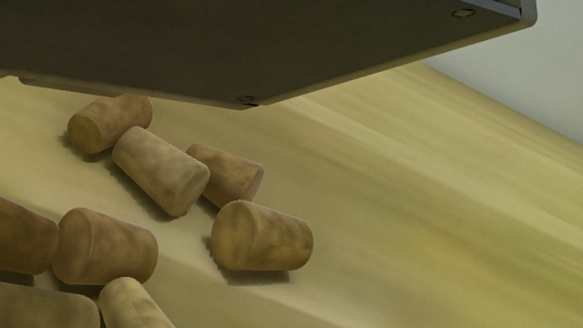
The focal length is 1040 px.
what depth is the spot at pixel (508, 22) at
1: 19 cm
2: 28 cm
1

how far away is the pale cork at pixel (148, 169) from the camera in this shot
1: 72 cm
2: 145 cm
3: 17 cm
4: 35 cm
4

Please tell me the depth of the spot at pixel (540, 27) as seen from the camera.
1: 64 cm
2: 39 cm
1

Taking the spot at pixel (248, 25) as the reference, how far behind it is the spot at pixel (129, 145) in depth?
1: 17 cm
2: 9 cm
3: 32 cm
1

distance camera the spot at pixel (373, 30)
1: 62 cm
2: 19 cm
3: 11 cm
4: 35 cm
2

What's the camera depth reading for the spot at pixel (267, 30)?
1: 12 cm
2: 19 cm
2

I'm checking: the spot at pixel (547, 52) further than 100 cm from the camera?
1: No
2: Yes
1

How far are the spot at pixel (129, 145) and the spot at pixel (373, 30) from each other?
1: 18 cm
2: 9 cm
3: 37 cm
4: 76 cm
1

